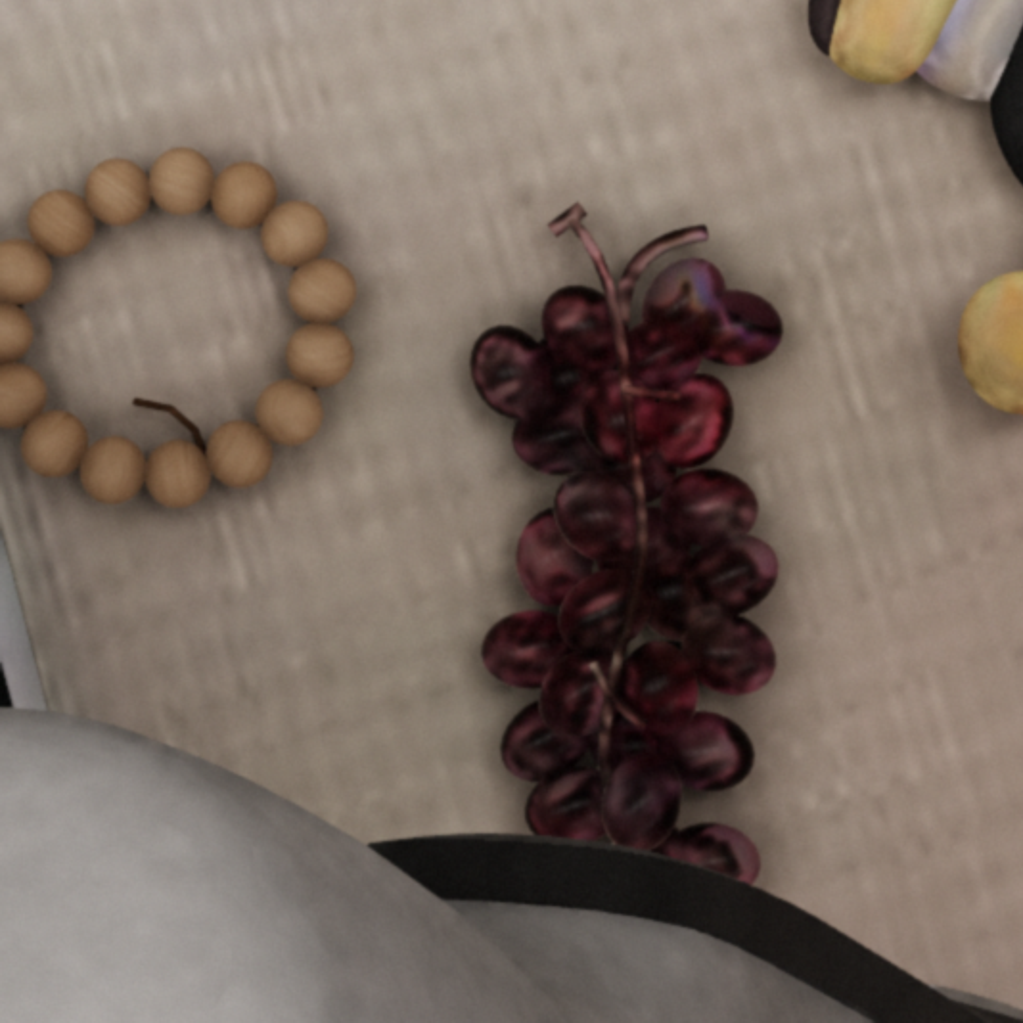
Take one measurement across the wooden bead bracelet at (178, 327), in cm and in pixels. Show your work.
Physical size ≈ 7.8 cm
Edge pixels: (178, 147), (178, 507)
Size in pixels = 507 − 147 = 360 px
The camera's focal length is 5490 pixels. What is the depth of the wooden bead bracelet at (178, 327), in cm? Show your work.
Depth = focal length × physical size ÷ size in pixels = 5490 × 7.8 ÷ 360 = 119.0 cm
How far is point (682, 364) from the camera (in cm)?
118.5
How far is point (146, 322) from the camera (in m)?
1.201
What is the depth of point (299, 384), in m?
1.189
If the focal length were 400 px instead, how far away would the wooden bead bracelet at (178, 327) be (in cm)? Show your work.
Depth = focal length × physical size ÷ size in pixels = 400 × 7.8 ÷ 360 = 8.7 cm
